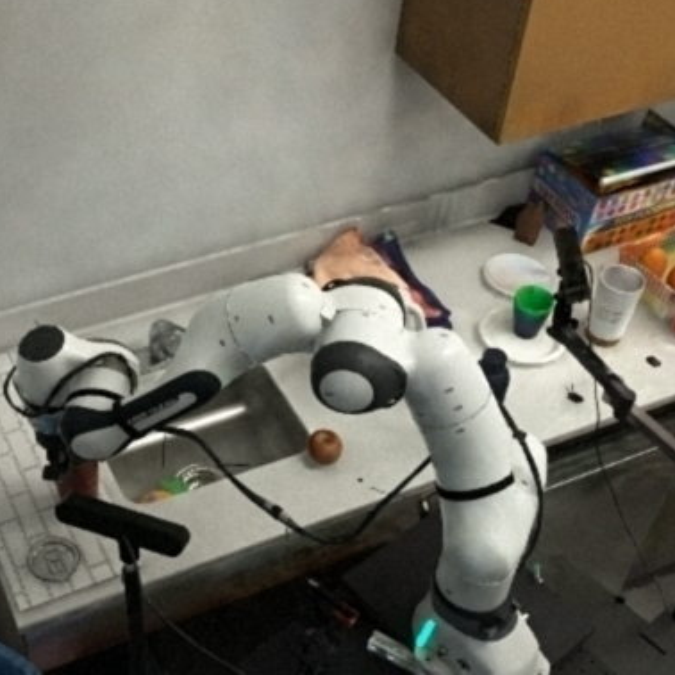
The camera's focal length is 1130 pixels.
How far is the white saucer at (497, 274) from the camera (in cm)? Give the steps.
Real size ≈ 14.4 cm
Edge pixels: (483, 275), (550, 275)
Apparent size = 550 - 483 = 67 px
Depth = focal length * real size / apparent size = 1130 * 14.4 / 67 = 242.9 cm
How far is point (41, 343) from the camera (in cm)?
162.2
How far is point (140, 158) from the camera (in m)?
2.143
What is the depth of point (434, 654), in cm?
179.2
